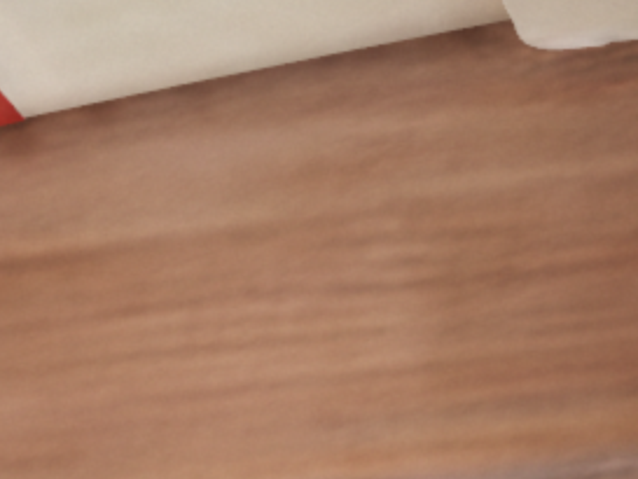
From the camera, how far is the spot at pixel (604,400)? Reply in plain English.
In this image, the depth of the spot at pixel (604,400) is roughly 0.500 m.
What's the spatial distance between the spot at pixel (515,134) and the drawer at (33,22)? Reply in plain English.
Measured in 3D, the distance from the spot at pixel (515,134) to the drawer at (33,22) is 0.088 m.
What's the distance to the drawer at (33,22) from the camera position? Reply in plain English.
The range from the camera to the drawer at (33,22) is 0.482 m.
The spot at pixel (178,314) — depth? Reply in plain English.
The photo places the spot at pixel (178,314) at a depth of 0.515 m.
